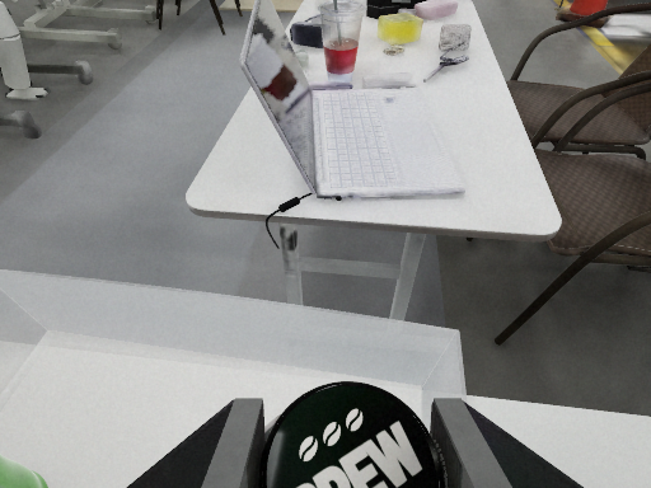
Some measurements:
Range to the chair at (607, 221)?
Looks like 39.4 in.
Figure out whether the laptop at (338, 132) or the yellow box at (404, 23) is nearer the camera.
The laptop is the nearer one.
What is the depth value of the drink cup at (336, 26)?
The depth is 32.4 in.
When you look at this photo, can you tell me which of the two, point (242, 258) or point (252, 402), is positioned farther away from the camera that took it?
Point (242, 258) is further.
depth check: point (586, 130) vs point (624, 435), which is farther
The farther one is point (586, 130).
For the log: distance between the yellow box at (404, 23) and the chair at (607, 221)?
Around 29.1 in.
